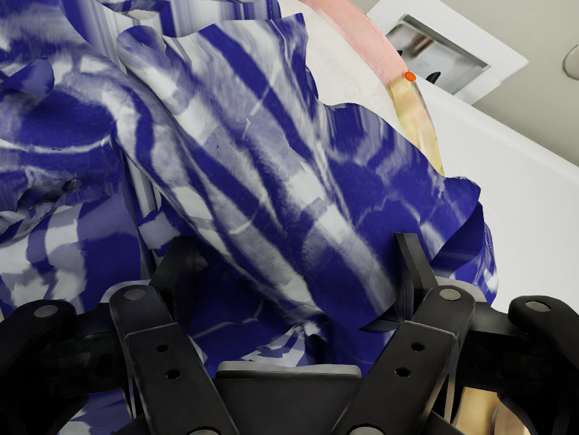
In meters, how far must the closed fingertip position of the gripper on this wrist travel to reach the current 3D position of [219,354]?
0.049

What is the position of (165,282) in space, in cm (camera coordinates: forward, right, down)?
(14.6, -3.2, 1.7)

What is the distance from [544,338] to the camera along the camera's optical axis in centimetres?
11.8

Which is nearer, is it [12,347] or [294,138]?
[12,347]

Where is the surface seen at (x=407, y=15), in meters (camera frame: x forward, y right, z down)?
(0.840, 0.178, -0.304)

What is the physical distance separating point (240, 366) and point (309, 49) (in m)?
0.369

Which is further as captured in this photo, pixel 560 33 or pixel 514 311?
pixel 560 33

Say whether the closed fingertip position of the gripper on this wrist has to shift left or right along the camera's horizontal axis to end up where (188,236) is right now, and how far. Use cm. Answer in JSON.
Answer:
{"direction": "left", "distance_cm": 3.4}

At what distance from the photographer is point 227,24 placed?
16.5cm

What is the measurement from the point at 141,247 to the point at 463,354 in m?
0.101

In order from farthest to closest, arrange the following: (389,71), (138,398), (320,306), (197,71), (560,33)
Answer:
1. (560,33)
2. (389,71)
3. (320,306)
4. (197,71)
5. (138,398)

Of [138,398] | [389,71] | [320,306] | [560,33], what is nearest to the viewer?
[138,398]

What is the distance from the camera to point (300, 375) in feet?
0.359

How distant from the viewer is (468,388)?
0.334 meters

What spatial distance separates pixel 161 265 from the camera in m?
0.155

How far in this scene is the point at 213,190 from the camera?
0.147m

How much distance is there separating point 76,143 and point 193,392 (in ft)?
0.296

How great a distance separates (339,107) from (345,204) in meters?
0.050

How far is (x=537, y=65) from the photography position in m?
0.925

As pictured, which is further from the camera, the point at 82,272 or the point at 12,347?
the point at 82,272

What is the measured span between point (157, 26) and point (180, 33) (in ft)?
0.034

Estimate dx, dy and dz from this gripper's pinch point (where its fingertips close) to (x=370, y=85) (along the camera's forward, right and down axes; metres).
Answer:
(0.287, 0.066, -0.123)

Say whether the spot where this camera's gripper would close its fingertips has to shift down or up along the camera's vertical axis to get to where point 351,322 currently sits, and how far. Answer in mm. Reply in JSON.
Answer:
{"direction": "down", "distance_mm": 20}

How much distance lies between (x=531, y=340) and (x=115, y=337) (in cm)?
9.5

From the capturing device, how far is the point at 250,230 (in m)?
0.153

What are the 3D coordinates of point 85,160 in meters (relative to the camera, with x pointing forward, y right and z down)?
(0.158, -0.057, -0.016)

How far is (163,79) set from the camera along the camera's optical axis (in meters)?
0.135
